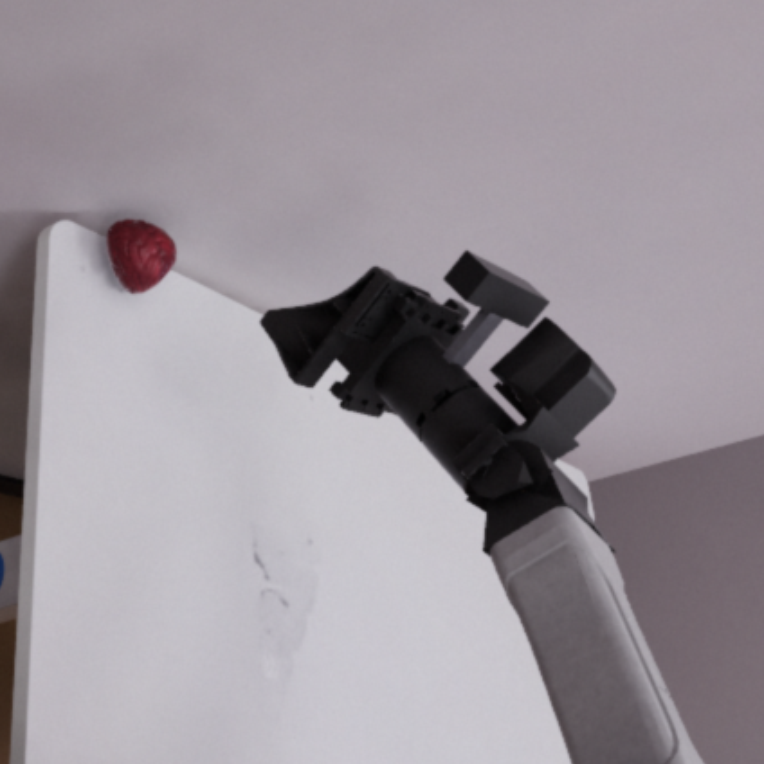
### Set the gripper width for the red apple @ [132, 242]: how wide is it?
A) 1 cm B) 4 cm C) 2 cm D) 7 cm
D

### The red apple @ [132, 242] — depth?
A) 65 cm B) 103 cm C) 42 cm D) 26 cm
B

